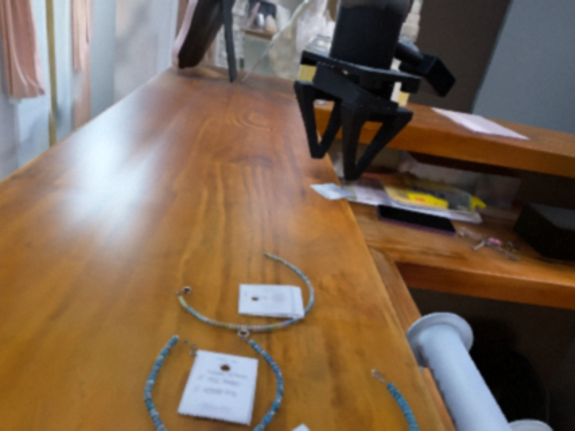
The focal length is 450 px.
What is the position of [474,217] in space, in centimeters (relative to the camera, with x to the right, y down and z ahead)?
(42.9, 0.5, 103.4)

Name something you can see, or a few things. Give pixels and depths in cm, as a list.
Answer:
- yellow package (423, 187): 106.0 cm
- black phone (438, 224): 94.6 cm
- blue bracelet (274, 367): 21.5 cm
- table mirror (197, 45): 92.8 cm

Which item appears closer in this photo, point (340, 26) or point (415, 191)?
point (340, 26)

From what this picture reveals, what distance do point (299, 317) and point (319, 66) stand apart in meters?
0.240

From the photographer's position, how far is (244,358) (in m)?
0.217

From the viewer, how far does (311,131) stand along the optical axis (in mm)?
449

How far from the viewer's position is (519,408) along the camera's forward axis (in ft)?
4.348

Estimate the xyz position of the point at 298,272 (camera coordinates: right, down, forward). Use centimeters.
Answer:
(0.7, 3.8, 29.7)

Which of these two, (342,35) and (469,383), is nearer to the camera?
(469,383)

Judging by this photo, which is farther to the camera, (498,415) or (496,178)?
(496,178)

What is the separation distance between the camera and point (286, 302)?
26.2cm

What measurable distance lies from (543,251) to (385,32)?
0.743 meters

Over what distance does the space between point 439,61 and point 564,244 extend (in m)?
0.674

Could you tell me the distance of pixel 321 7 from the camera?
2.899 ft

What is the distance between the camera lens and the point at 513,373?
139.4 centimetres

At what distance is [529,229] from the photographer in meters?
0.975

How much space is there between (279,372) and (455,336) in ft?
0.400

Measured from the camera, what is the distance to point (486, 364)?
4.559ft
